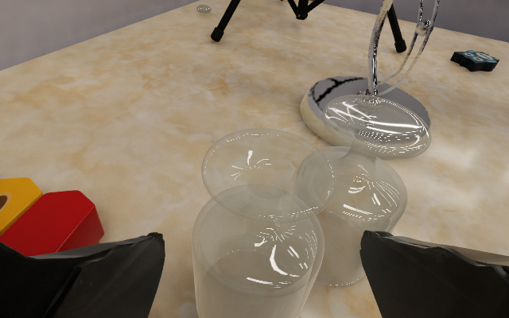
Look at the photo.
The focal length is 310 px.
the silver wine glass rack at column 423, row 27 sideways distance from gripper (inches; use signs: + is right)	6
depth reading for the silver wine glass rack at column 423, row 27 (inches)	11
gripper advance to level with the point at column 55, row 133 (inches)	7
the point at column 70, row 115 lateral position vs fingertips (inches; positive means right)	-8
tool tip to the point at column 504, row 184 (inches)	12
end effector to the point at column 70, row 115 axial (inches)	8
